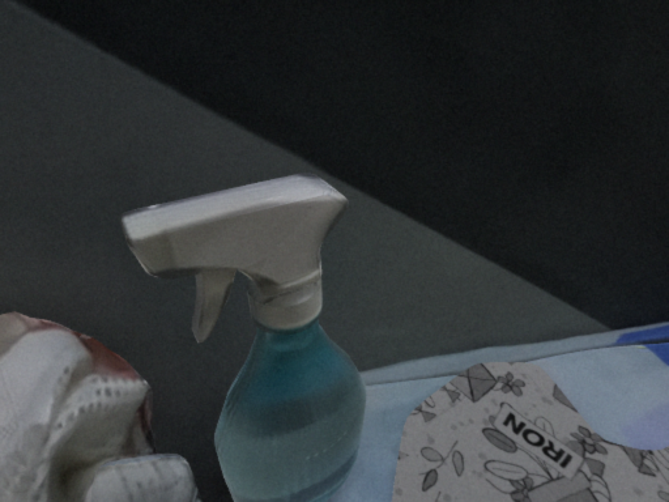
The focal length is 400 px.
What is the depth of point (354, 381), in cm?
22.6
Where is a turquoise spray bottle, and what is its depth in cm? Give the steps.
Position in the image: (311, 451)
Edges: (222, 410), (364, 410)
Size in pixels = 364 − 222 = 142 px
True size ≈ 8.1 cm
Distance = focal length × true size / size in pixels = 400 × 8.1 / 142 = 22.8 cm
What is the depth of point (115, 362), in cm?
26.1
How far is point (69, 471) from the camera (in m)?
0.226
